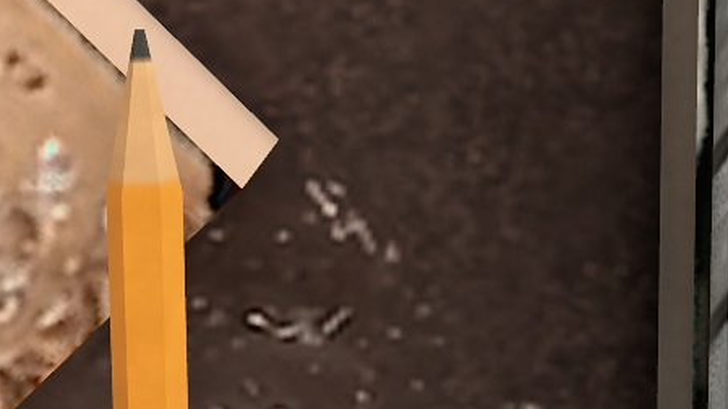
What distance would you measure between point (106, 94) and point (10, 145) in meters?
0.015

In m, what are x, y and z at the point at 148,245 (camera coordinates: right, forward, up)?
(-0.022, 0.142, -0.004)

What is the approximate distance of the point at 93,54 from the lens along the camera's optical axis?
0.189m

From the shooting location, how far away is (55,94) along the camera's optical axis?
189 millimetres

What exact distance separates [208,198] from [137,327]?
52mm

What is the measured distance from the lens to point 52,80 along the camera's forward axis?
189 millimetres

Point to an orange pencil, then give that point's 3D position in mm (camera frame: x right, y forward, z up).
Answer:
[133, 258], at (-23, 142, -5)

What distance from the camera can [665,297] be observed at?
10.40 inches

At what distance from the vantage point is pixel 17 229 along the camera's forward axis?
0.191 metres

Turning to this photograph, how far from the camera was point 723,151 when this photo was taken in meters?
0.267

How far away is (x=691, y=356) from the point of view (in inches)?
9.73

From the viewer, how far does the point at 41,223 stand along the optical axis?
192mm

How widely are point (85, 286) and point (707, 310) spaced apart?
109mm

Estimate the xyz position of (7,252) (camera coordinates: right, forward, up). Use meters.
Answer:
(-0.048, 0.192, -0.007)
